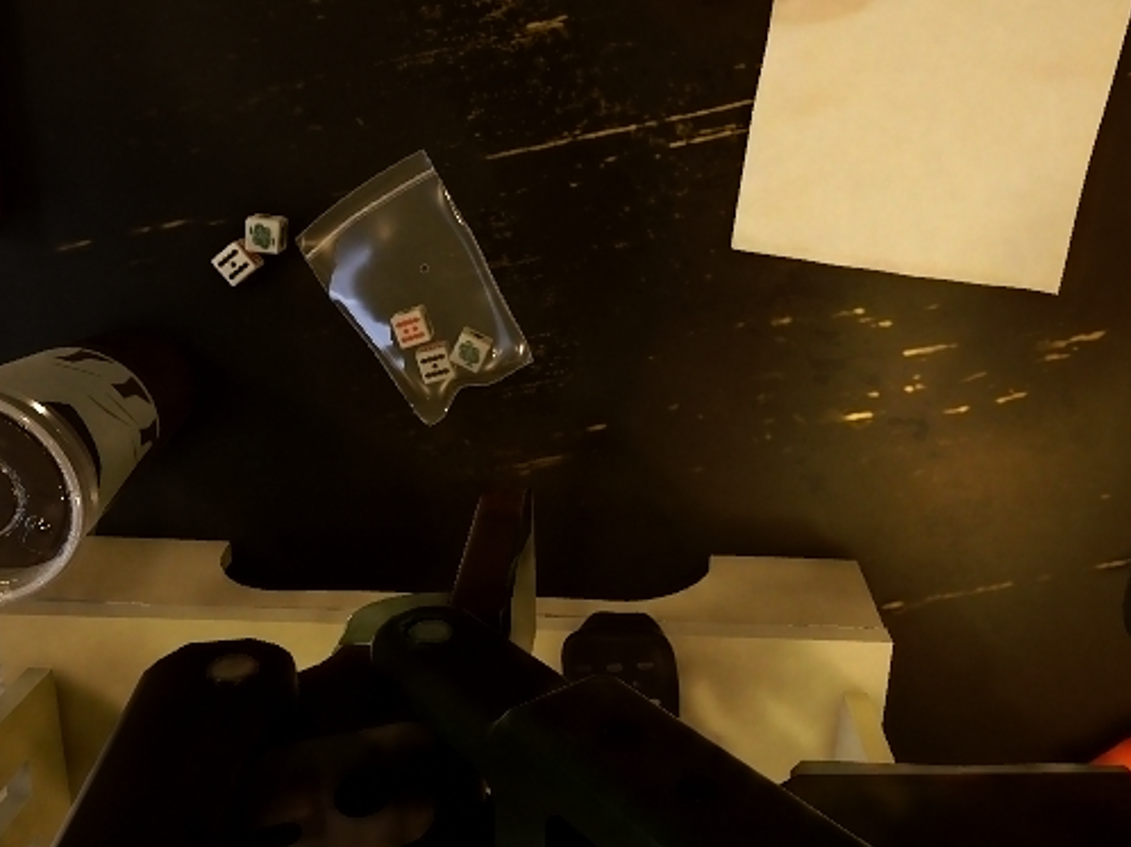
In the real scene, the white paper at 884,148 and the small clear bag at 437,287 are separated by 22.6 cm, point to point.
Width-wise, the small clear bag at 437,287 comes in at 7.3 cm.
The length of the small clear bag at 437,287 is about 11.2 cm.
